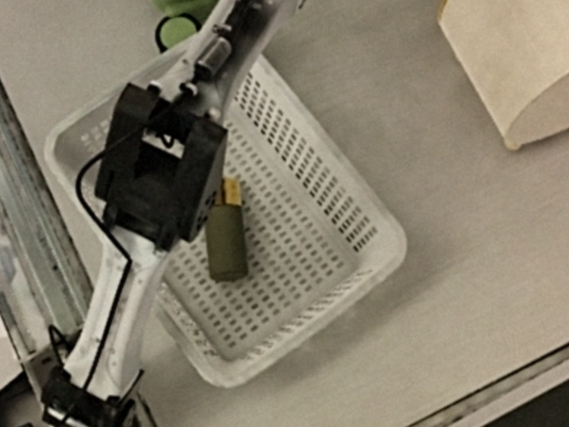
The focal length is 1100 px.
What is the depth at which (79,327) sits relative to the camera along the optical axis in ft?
3.998

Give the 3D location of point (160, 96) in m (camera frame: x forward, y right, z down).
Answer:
(0.877, -0.099, -0.094)

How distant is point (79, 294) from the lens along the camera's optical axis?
1.239 m

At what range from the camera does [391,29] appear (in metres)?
1.366

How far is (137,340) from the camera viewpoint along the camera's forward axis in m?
1.030

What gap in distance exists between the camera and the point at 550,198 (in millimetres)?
1307

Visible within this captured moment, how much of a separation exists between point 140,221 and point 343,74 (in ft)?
1.555

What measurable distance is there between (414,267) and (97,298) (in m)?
0.429

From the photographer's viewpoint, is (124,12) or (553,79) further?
(124,12)

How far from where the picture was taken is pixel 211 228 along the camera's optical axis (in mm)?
1236

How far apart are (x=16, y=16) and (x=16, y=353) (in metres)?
0.416

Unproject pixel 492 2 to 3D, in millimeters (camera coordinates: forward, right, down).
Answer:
(1143, 218, -221)

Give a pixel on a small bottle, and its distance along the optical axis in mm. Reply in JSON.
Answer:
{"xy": [218, 246], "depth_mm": 1227}

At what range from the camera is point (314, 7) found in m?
1.371

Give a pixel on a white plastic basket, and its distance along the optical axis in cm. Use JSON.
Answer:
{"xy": [395, 244], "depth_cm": 117.2}

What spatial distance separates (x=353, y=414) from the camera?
4.008 ft

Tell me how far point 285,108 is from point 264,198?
0.122 meters
